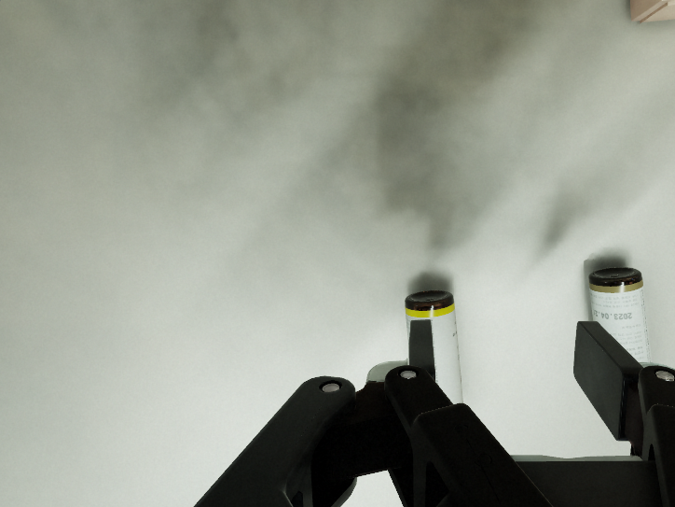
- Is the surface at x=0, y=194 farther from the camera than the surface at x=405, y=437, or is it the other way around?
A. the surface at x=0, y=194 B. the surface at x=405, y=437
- A
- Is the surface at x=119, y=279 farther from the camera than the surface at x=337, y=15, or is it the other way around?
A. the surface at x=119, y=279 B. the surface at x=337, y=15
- A
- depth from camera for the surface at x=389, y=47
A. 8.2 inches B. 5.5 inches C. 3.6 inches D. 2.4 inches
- A
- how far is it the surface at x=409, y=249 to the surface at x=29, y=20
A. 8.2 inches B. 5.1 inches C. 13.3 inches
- A
